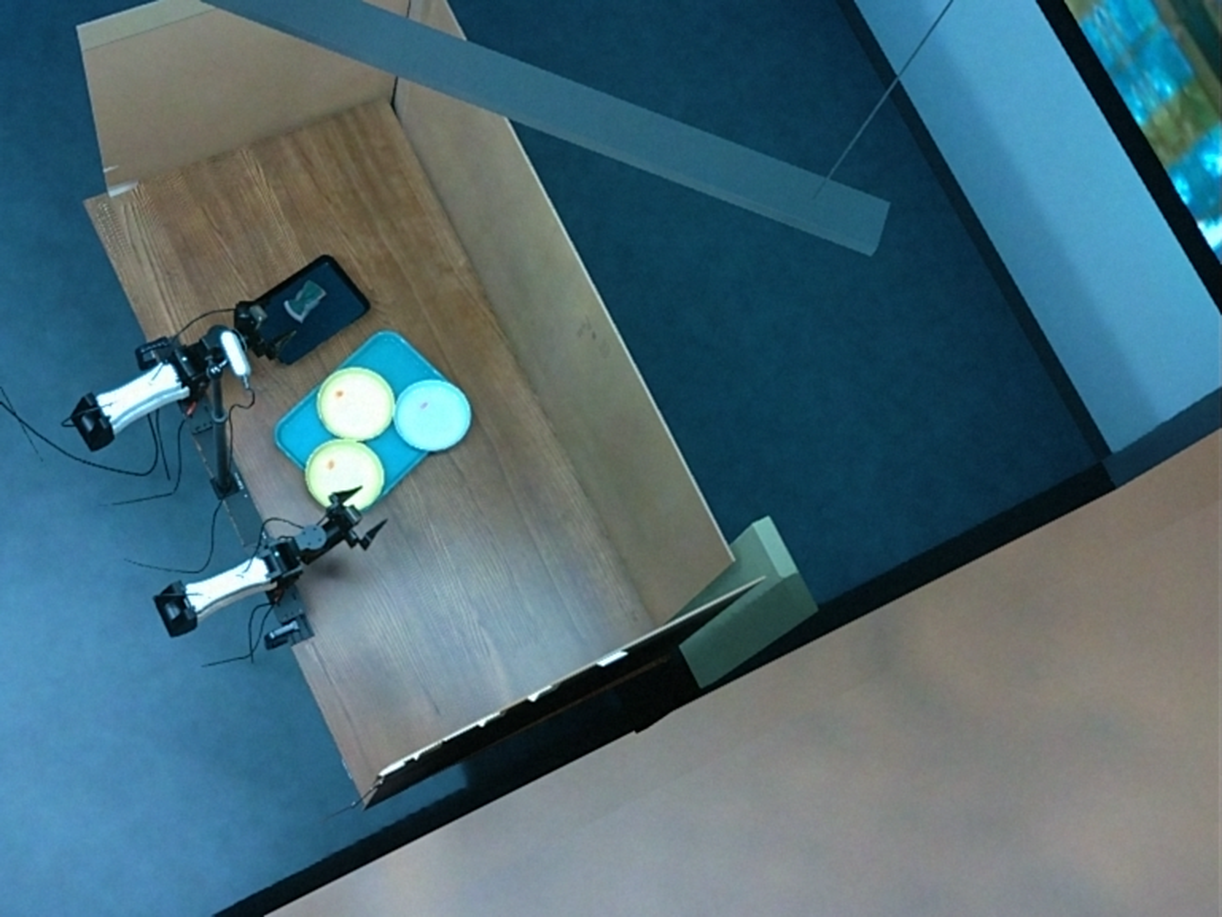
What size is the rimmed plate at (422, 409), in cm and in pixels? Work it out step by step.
True span ≈ 18.4 cm
Opposite edges: (393, 415), (469, 415)
Span in the image = 469 − 393 = 76 px
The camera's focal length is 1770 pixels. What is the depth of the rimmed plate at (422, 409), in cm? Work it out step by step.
Depth = focal length × true span / span in the image = 1770 × 18.4 / 76 = 428.5 cm
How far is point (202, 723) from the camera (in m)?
4.717
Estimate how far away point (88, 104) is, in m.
5.157
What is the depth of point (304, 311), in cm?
430.9
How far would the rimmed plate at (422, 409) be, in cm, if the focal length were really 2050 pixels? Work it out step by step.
Depth = focal length × true span / span in the image = 2050 × 18.4 / 76 = 496.3 cm
